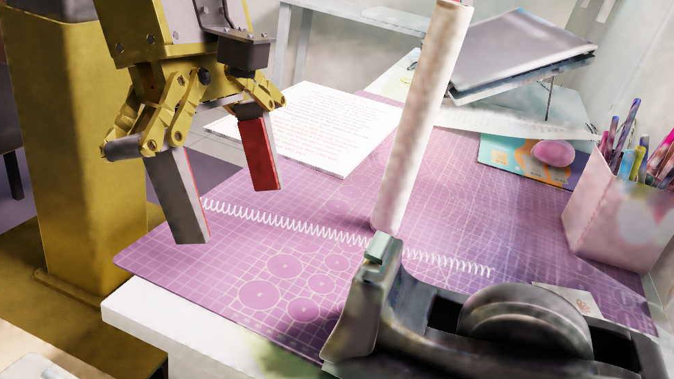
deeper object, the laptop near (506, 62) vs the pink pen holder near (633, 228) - The laptop
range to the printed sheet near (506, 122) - 0.779 m
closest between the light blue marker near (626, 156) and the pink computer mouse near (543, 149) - The light blue marker
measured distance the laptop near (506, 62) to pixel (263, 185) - 0.660 m
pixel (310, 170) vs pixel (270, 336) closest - Pixel (270, 336)
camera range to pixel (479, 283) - 0.428 m
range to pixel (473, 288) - 0.420 m
